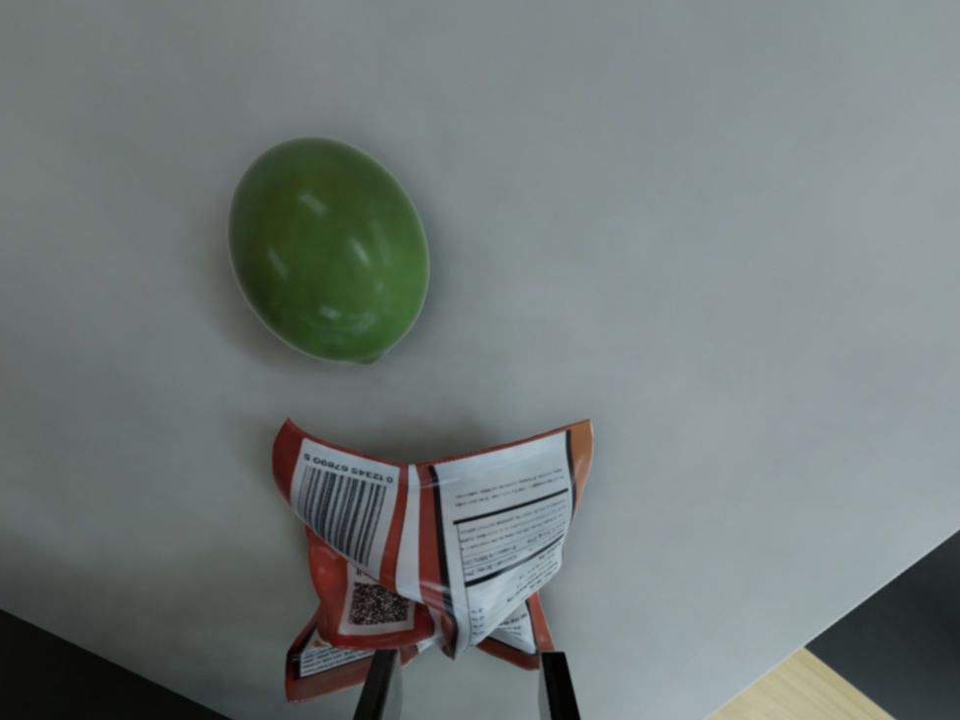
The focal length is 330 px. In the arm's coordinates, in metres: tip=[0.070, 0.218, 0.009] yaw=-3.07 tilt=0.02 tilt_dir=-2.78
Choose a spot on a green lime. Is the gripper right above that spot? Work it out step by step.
Green lime: pixel (360, 289)
Going straight down, the gripper lands at: (470, 625)
Error right in the picture ≈ -0.028 m
Error up in the picture ≈ 0.109 m
Picture right, in the arm's axes = (cos(yaw), sin(yaw)) = (cos(-3.07), sin(-3.07)) = (-0.997, -0.072)
Picture up, in the arm's axes = (-sin(yaw), cos(yaw)) = (0.072, -0.997)
Move = error right * picture right + error up * picture up = -0.028 * (-0.997, -0.072) + 0.109 * (0.072, -0.997) = (0.036, -0.107) m
Target = tip + move = (0.070, 0.218) + (0.036, -0.107) = (0.106, 0.111) m
Length of the move = sqrt(0.036^2 + (-0.107)^2) = 0.113 m
Lined up (within 0.02 m)? 0.113 >= 0.02, so no
